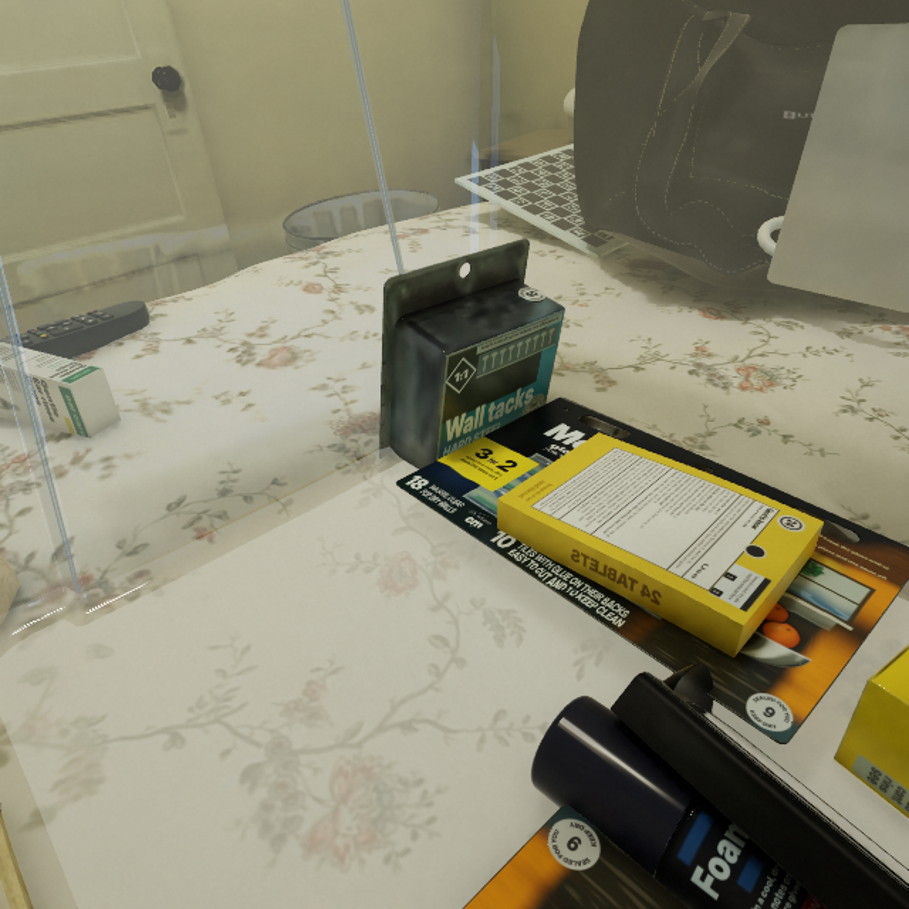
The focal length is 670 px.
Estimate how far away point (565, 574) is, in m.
0.278
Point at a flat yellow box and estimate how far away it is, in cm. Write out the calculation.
Pixel: (705, 540)
Opposite edges: (549, 465), (783, 592)
Size in the image = √((783 − 549)² + (592 − 465)²) = 266 px
True size ≈ 11.1 cm
Depth = focal length × true size / size in the image = 670 × 11.1 / 266 = 28.0 cm
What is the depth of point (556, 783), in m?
0.201
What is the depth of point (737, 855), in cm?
17.3
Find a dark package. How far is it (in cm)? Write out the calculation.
Pixel: (503, 351)
Opposite edges: (380, 379), (562, 327)
Size in the image = √((562 − 380)² + (379 − 327)²) = 189 px
True size ≈ 10.5 cm
Depth = focal length × true size / size in the image = 670 × 10.5 / 189 = 37.2 cm
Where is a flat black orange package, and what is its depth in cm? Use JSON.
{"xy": [841, 618], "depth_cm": 25.4}
